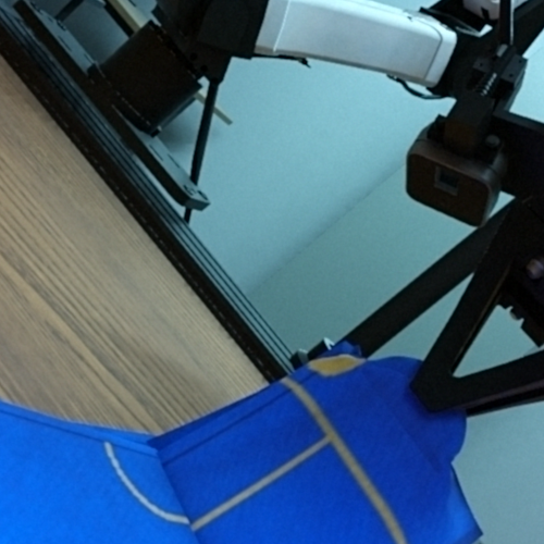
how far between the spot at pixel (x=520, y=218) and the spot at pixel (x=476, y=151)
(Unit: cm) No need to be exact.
~4 cm
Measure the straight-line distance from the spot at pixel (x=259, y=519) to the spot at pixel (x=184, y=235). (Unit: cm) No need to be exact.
30 cm or so.
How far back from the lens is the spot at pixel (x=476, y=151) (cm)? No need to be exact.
Somewhere near 26 cm.
